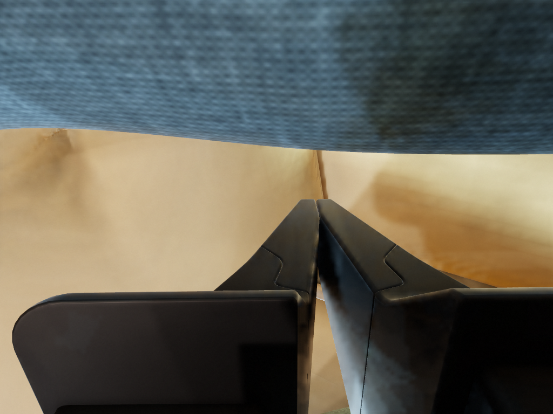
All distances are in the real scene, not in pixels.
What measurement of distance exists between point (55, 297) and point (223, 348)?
1.7cm

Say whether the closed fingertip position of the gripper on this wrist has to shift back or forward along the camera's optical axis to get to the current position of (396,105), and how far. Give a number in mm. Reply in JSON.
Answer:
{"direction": "back", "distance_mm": 34}

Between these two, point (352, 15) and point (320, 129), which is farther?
point (320, 129)

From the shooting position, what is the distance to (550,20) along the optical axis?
6.2cm

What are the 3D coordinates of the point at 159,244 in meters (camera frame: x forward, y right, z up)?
(0.267, -0.077, -0.025)

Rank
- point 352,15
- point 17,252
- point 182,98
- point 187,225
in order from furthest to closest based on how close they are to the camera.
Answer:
point 187,225 → point 17,252 → point 182,98 → point 352,15

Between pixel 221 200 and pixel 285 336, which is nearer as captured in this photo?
pixel 285 336

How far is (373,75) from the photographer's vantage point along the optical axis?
7.2cm

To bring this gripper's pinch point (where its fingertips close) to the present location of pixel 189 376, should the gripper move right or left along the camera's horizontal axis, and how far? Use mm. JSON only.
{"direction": "left", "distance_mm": 20}

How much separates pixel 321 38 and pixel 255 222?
24.1cm

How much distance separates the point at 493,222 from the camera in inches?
11.23

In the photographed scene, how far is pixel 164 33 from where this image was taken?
0.067m

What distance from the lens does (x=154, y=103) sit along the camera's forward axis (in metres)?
0.086

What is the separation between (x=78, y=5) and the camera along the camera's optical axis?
6.3 centimetres

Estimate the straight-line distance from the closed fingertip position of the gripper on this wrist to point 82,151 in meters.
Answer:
0.193

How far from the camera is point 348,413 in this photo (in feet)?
0.585

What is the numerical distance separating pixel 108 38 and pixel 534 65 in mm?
73

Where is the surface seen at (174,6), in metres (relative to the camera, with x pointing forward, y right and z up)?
(0.062, -0.016, 0.031)

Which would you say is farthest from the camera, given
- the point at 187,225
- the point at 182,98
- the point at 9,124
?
the point at 187,225

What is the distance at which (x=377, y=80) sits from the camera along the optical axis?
7.3 centimetres

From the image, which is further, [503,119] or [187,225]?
[187,225]

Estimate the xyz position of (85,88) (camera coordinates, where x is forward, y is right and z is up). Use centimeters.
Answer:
(8.2, -3.9, 2.4)

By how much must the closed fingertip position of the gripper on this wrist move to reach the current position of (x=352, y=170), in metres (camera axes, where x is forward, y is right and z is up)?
(0.215, 0.051, 0.032)

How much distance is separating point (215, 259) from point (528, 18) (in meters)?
0.259

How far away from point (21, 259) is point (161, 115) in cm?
19.2

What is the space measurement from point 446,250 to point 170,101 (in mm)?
294

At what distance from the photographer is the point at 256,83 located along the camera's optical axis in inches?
2.99
